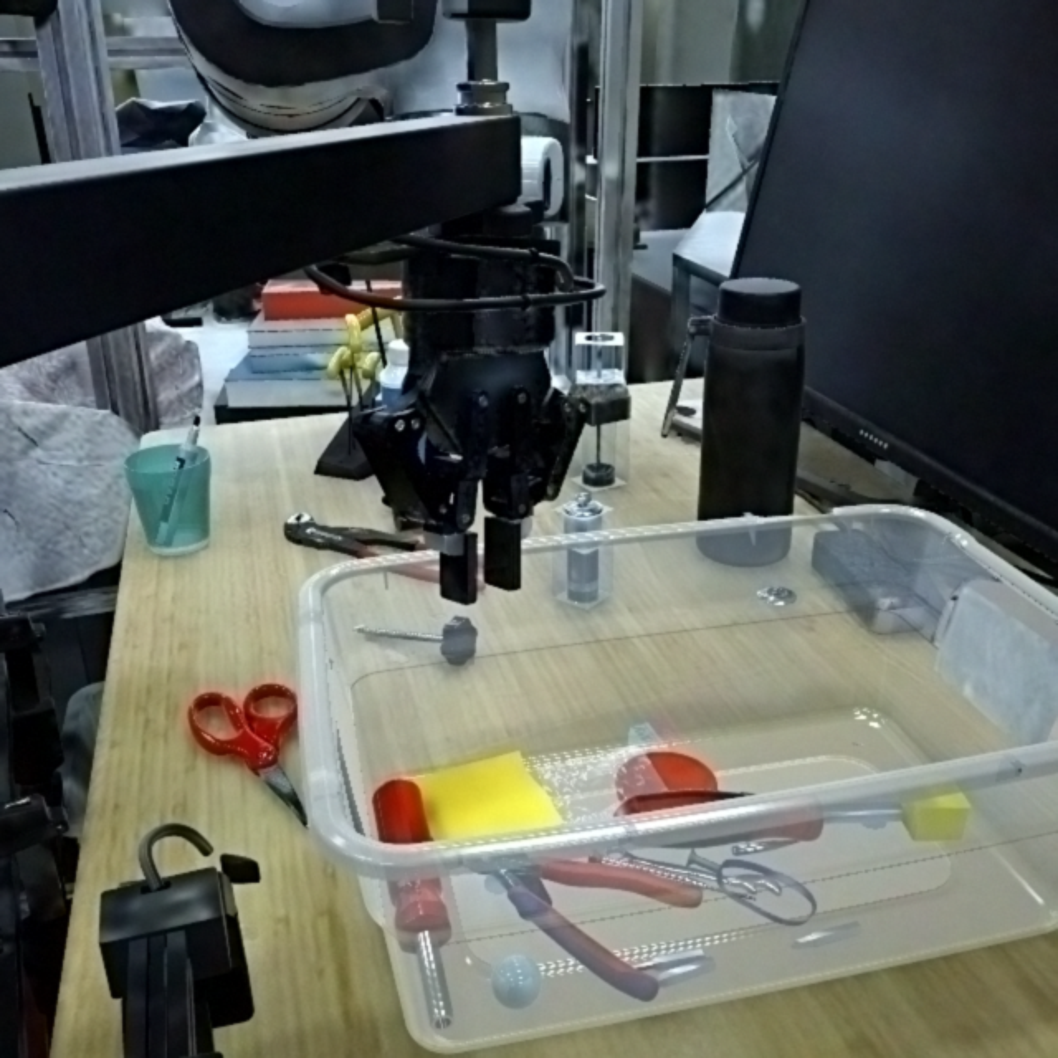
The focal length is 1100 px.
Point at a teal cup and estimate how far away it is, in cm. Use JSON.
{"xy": [164, 493], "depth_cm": 94.4}
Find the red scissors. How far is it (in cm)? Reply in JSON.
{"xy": [275, 728], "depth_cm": 71.0}
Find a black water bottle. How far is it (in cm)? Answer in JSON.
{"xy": [766, 387], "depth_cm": 86.9}
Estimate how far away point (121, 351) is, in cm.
132.3
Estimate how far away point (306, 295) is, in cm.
149.6
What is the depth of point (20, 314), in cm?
17.0
